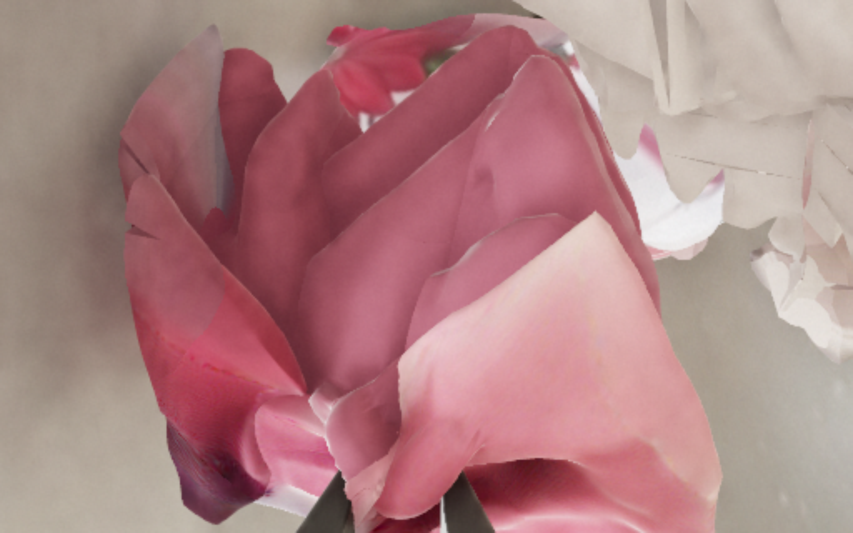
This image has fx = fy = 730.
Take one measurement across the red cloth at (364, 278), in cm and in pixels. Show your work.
True size ~ 9.3 cm
Edge pixels: (125, 278), (658, 278)
Size in the image = 658 - 125 = 533 px
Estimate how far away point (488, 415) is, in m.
0.11
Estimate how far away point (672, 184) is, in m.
0.20
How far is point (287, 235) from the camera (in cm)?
14.8
